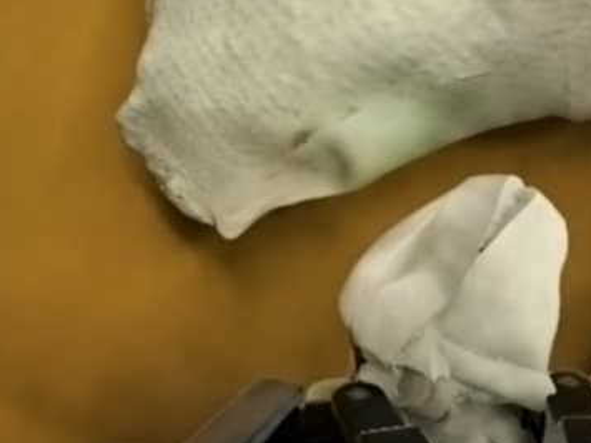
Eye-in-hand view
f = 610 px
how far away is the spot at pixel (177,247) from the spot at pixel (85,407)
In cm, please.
8.7

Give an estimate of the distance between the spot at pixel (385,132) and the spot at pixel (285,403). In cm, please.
8.2

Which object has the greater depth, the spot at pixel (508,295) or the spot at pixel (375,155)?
spot at pixel (375,155)

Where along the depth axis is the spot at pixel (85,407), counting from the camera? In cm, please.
24.9

